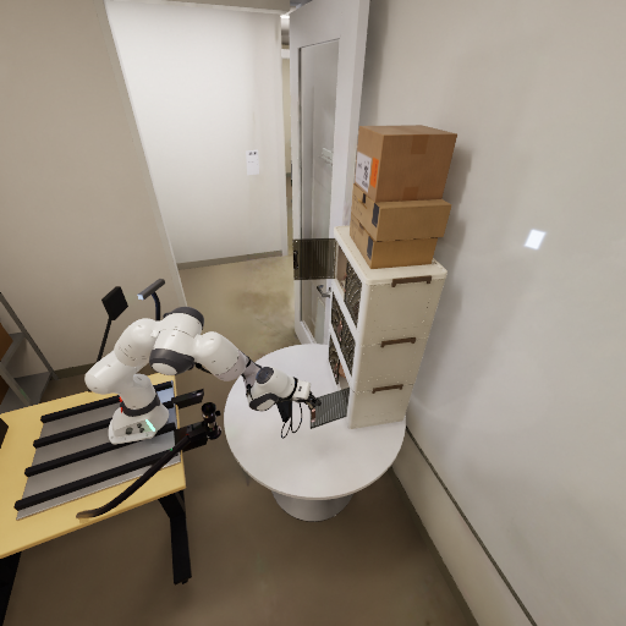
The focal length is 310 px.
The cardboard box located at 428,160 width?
316 millimetres
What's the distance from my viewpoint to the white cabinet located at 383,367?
1284 millimetres
